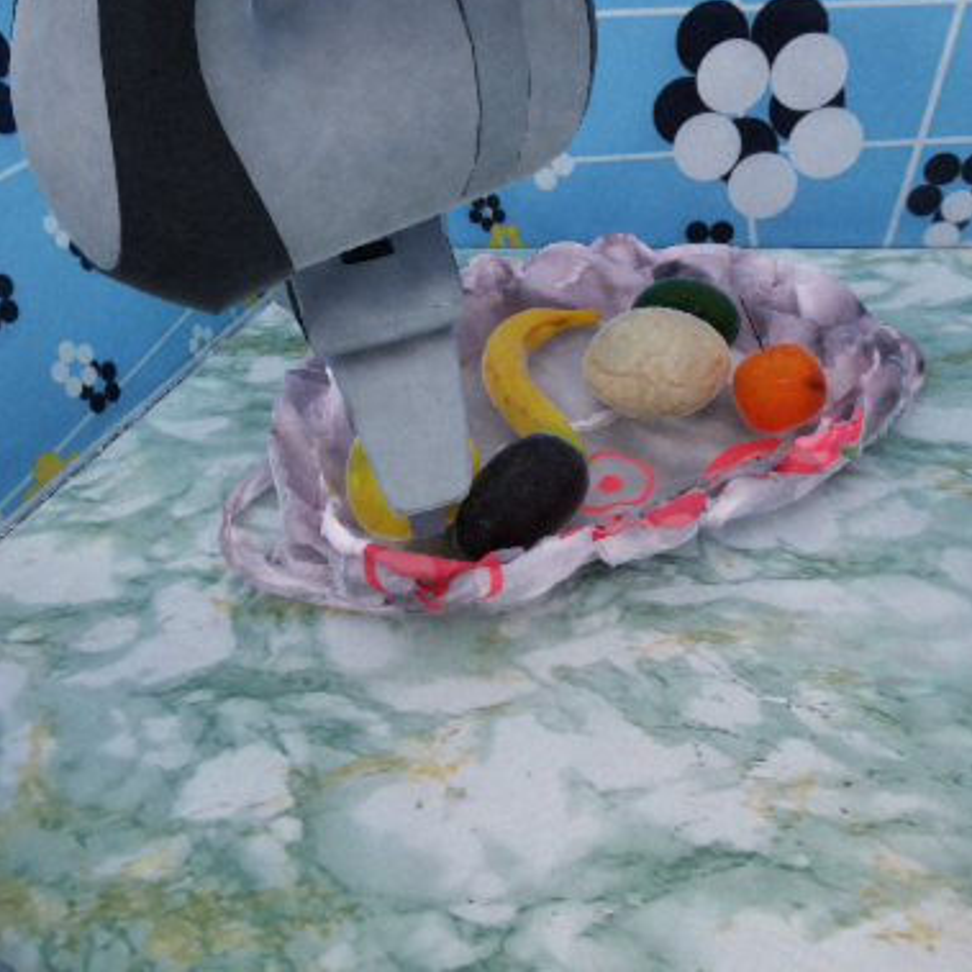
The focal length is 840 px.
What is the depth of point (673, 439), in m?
0.504
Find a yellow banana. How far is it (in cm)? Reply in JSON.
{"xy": [511, 365], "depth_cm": 55.3}
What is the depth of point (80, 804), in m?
0.370
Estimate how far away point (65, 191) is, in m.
0.218
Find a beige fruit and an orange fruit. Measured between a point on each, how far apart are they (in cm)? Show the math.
Beige fruit: at (639, 362), depth ≈ 49.8 cm
Orange fruit: at (793, 396), depth ≈ 46.7 cm
Offset across the image ≈ 8.2 cm
Depth offset = 49.8 − 46.7 = 3.1 cm
Total distance = √(offset across the image² + depth offset²) = √(8.2² + 3.1²) = 8.8 cm
